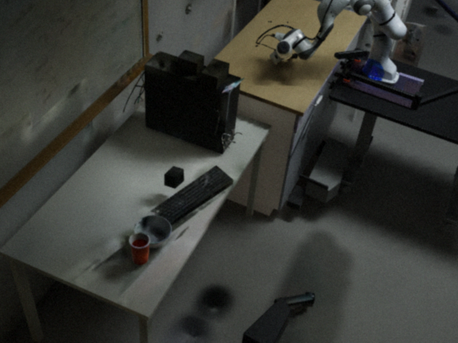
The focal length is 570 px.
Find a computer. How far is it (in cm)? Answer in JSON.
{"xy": [178, 107], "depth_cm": 293.3}
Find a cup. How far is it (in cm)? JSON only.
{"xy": [143, 240], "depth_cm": 244.6}
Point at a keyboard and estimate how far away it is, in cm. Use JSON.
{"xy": [217, 183], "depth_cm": 282.9}
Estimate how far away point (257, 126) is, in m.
3.231
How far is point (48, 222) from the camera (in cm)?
256.7
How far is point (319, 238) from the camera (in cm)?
366.0
